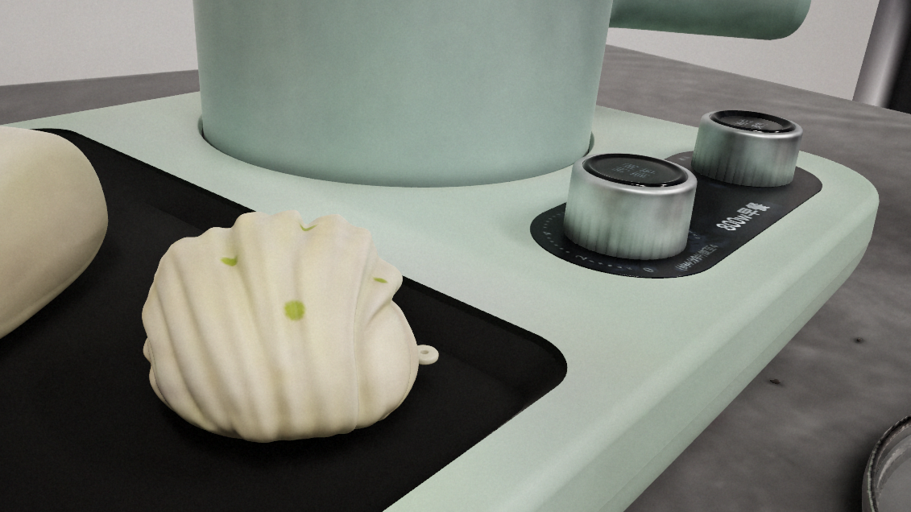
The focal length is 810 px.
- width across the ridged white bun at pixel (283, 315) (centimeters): 4.7
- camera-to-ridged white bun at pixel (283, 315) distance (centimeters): 13.7
